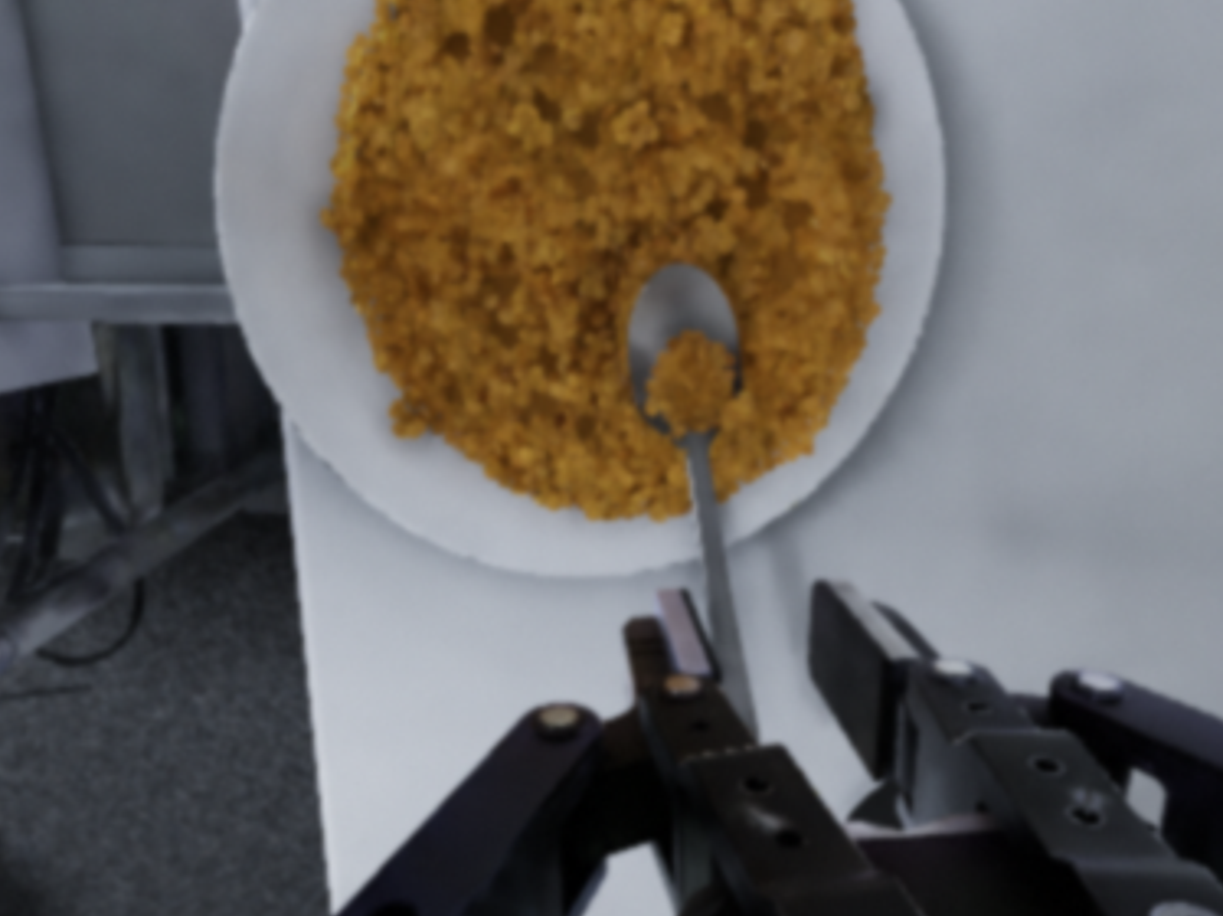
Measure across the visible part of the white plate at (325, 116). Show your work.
True span ~ 18.7 cm
Edges: (216, 186), (944, 186)
Span in pixels = 944 - 216 = 728 px
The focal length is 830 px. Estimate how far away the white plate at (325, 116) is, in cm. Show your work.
Distance = focal length * true span / span in pixels = 830 * 18.7 / 728 = 21.3 cm
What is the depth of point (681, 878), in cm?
10.5
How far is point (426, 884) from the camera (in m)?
0.086
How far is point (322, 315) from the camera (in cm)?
22.7
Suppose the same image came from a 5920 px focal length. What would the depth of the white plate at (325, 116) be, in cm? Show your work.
Distance = focal length * true span / span in pixels = 5920 * 18.7 / 728 = 152.1 cm
